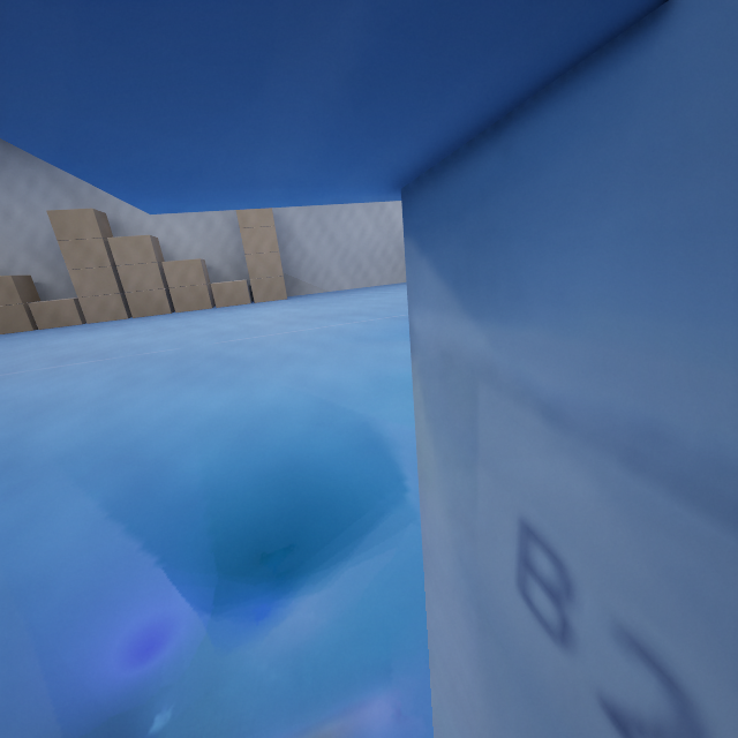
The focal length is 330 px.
Question: Which one is more distant from the lens: pixel (549, 491) or pixel (429, 496)?
Answer: pixel (429, 496)

Question: depth of pixel (693, 353)
No need to be exact.
Answer: ~3 cm

Question: For the log: distance between pixel (693, 353) and pixel (429, 496)? No need to be exact.
Answer: ~9 cm

Question: Guess how far pixel (626, 145) is from the lens. No need to be exact.
Answer: ~3 cm

Question: I want to know how far pixel (647, 596) is from the camera. No need to be exact.
Answer: ~4 cm

Question: distance camera pixel (612, 262)
No need to be exact.
Answer: ~3 cm

